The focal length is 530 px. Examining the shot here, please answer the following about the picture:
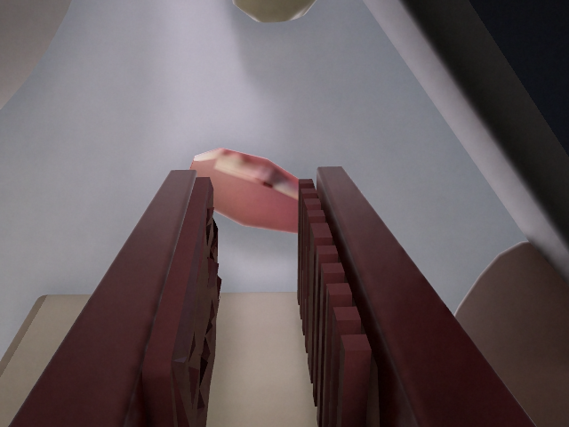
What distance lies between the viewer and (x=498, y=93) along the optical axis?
0.045m

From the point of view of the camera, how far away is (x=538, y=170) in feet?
0.154

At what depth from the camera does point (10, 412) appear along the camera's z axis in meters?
0.082

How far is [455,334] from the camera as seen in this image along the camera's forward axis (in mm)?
40

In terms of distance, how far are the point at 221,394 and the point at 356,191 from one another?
3.9 cm

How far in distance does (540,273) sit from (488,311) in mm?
10

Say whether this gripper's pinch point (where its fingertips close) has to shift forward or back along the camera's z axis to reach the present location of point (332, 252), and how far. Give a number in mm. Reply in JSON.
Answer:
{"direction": "back", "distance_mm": 26}

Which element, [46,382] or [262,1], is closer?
[46,382]

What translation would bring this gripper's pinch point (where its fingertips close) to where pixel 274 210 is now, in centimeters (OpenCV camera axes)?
(0.2, -0.4, 0.8)

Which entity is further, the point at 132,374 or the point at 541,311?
the point at 541,311

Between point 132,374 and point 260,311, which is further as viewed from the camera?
point 260,311

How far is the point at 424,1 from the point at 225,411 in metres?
0.063

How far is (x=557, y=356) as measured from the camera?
6.8 centimetres

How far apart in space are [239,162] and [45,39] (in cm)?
3.4

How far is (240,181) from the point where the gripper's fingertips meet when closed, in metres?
0.012

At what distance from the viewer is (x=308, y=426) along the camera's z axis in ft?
0.248

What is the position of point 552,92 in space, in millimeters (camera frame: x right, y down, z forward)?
(22, -10, 44)

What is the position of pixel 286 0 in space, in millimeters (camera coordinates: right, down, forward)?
(0, -31, 76)

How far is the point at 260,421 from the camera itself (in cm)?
7.7

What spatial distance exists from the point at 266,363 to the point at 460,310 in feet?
0.123

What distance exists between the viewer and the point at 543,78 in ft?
0.143

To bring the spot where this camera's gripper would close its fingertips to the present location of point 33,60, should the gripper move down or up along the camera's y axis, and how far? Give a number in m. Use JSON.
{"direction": "up", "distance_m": 0.026}

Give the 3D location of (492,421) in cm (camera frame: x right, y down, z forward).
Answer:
(1.2, 1.2, 3.2)

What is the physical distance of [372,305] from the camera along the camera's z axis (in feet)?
0.144

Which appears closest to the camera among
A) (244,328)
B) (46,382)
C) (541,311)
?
(46,382)

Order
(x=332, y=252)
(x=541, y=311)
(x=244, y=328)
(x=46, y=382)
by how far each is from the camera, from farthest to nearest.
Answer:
(x=244, y=328) > (x=541, y=311) > (x=332, y=252) > (x=46, y=382)
